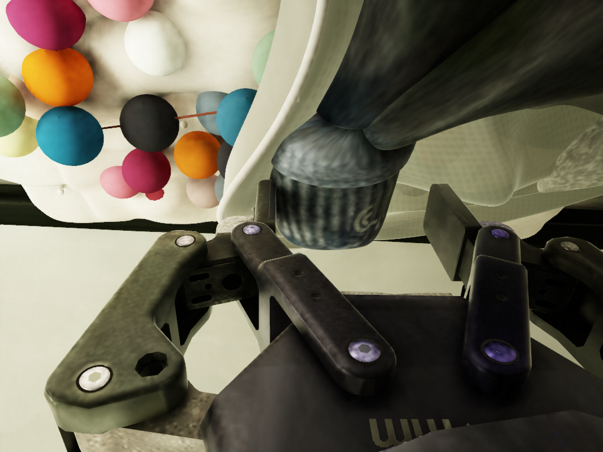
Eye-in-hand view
Input: distance from camera to the surface at [3, 263]?
a: 27.0 inches
b: 13.4 inches
Output: b
Input: Tell me the distance from the viewpoint to the surface at [360, 21].
a: 4.8 inches
b: 8.0 inches
c: 2.8 inches
d: 1.7 inches
Output: a
Input: How far off is the surface at [261, 86] from whoever took this picture?
a: 5.5 inches
b: 3.1 inches
c: 1.7 inches
d: 1.0 inches
Output: a
Input: What's the range from the camera to the surface at [388, 112]?
a: 3.2 inches
b: 5.1 inches
c: 2.0 inches
d: 8.1 inches
Output: b
Input: What depth does the camera see the surface at [194, 293] at?
a: 2.3 inches
b: 4.7 inches
Output: b
Input: How far is the surface at [221, 304] from where the picture was taken?
a: 19.6 inches
b: 13.6 inches
Output: b
Input: How much distance separates the camera from the surface at [216, 97]?
a: 33.2 inches
b: 67.5 inches
c: 8.1 inches
d: 16.4 inches
Output: c
